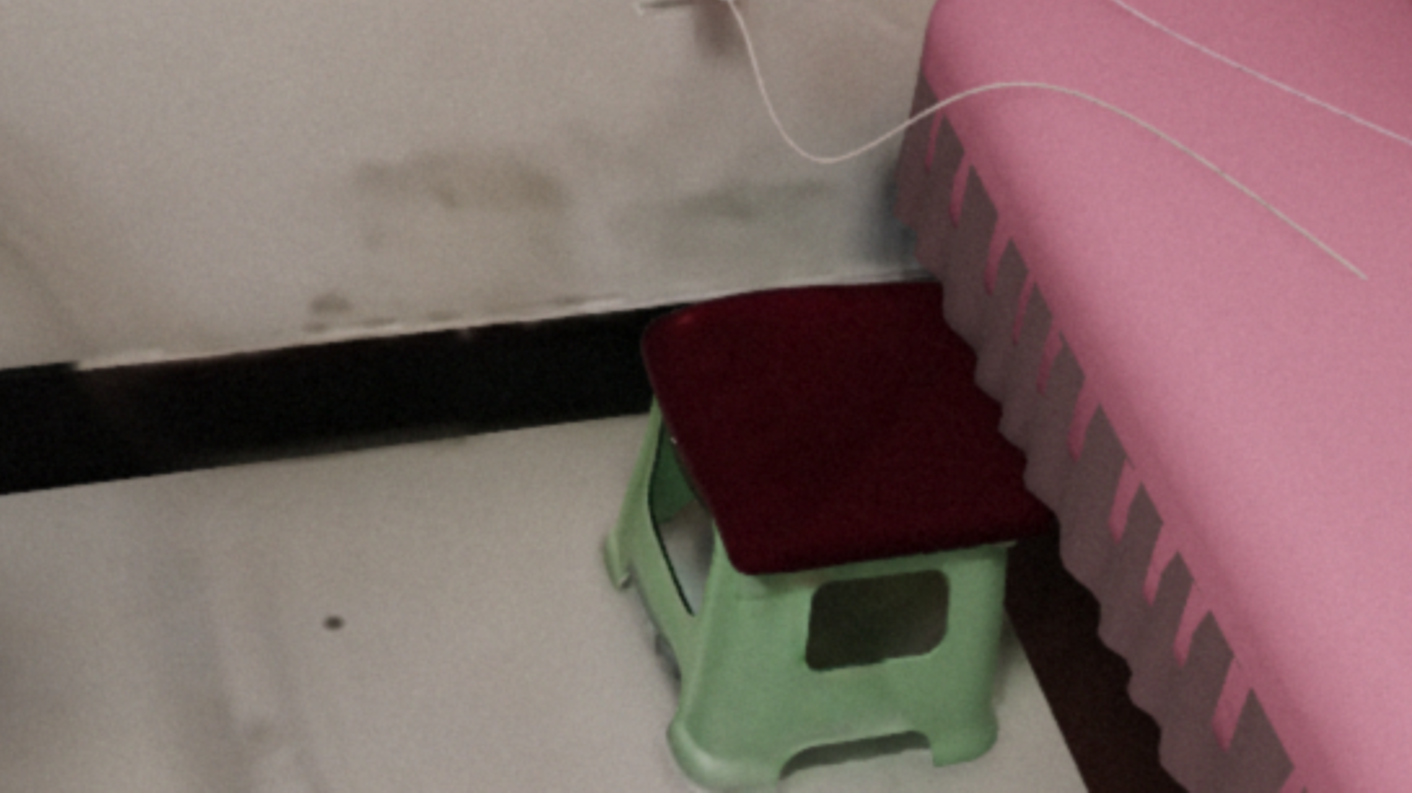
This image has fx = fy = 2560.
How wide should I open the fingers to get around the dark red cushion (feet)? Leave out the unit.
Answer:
0.9
